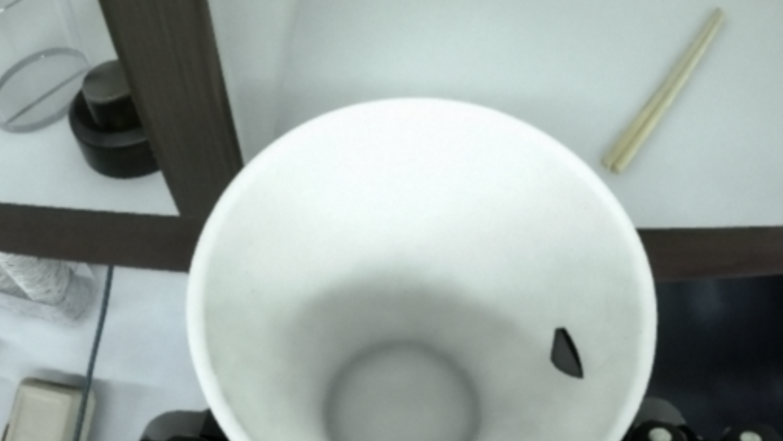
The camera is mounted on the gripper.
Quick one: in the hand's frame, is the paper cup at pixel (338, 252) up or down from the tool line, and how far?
1.8 cm up.
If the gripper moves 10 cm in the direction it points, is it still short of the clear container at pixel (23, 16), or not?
Yep.
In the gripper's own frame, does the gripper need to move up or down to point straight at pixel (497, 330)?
Down.
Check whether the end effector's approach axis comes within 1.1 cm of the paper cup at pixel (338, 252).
Nope.
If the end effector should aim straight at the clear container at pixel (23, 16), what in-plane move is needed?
18.3 cm left and 8.2 cm up.
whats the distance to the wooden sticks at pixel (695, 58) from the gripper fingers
30.7 cm.
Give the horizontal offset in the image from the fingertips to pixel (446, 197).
0.9 cm right.
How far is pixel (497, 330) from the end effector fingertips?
3.6 cm.
